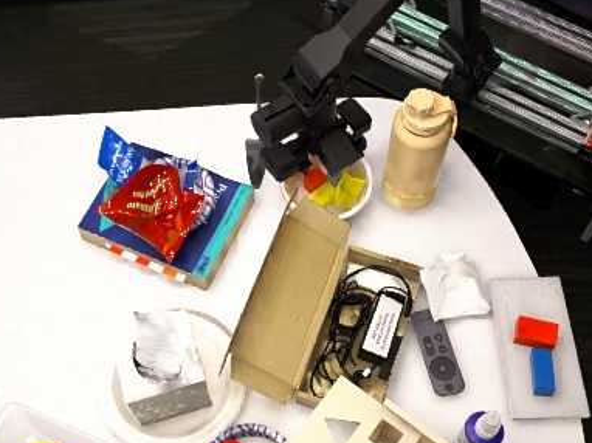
(1) How far apart, point to point, are the cardboard box at column 287, row 304 and the tan water bottle at column 417, row 182?
Solution: 29 cm or so.
(2) At what distance from the camera does the cardboard box at column 287, row 304 appear?
Solution: It's roughly 127 cm from the lens.
(3) Can you tell how far the spot at column 265, row 67 is from the camera?
Solution: 256 cm.
(4) between the spot at column 566, row 284 and the spot at column 326, row 130 which is further from camera
Solution: It would be the spot at column 566, row 284.
(5) Estimate how far from the lens the white crumpled tissue at column 462, row 288 is.
Solution: Roughly 135 cm.
